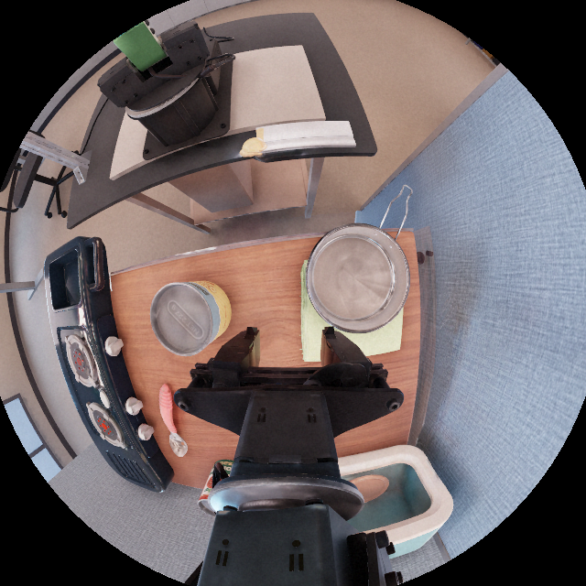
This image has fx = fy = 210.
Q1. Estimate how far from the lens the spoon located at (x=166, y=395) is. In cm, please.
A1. approx. 21.9 cm

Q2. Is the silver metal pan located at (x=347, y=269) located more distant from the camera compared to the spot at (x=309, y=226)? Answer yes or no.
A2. no

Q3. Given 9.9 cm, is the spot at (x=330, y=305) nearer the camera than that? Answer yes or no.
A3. no

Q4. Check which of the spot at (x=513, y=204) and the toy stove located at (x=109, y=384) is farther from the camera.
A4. the toy stove located at (x=109, y=384)

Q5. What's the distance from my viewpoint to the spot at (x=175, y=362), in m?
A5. approx. 0.228 m

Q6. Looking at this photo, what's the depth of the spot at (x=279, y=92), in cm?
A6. approx. 19.2 cm

